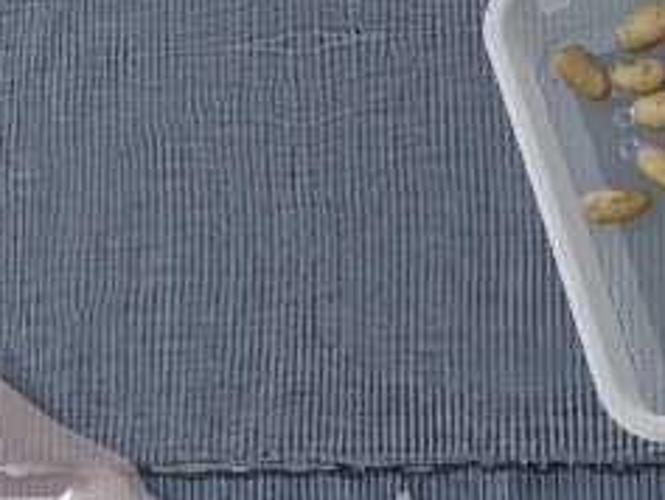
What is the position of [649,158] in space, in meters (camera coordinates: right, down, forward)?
(0.099, -0.029, 0.685)

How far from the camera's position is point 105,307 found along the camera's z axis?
0.727 meters

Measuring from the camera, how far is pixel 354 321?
70.6cm

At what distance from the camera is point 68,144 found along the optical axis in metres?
0.744

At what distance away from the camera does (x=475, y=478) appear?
0.683 meters

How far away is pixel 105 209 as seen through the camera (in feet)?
2.413

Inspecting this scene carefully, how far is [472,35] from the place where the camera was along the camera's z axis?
0.720m

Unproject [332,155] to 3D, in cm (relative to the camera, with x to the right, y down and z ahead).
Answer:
(0.0, -3.1, 72.1)

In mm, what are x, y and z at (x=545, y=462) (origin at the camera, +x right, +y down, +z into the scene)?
(66, 66, 680)

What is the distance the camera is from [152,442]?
0.711m

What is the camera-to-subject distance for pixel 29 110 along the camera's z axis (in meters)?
0.751

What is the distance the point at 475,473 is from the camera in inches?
26.91
